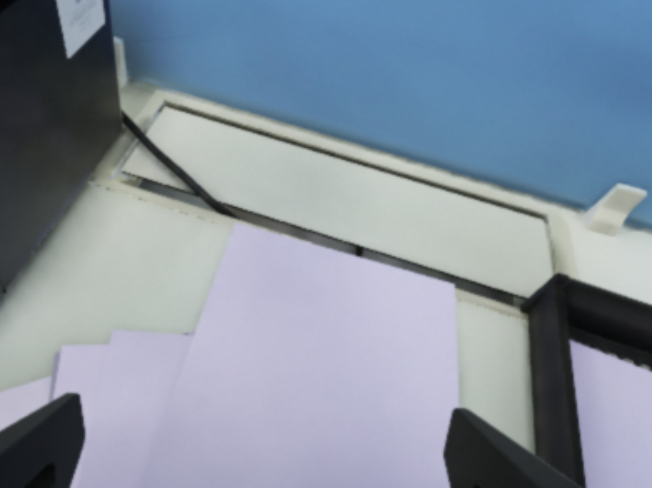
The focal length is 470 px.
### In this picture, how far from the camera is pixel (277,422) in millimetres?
336 mm

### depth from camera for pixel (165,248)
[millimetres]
403 mm

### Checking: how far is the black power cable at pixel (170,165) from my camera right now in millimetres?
442 mm

